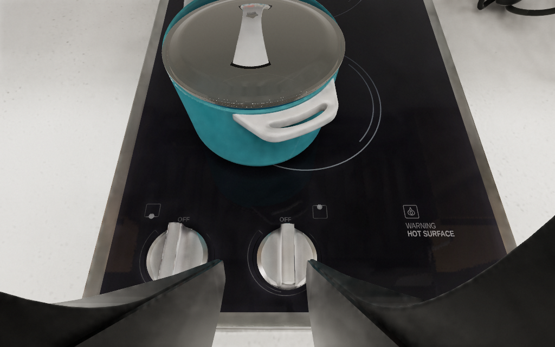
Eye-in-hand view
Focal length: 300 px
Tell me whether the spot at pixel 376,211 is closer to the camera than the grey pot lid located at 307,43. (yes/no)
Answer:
No
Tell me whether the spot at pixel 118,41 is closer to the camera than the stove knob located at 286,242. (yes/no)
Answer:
No
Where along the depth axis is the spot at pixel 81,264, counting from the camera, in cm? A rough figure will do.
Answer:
21
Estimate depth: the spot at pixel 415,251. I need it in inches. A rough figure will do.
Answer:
8
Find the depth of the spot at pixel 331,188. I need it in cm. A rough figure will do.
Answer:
23
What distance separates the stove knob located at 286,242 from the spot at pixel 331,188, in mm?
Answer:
62
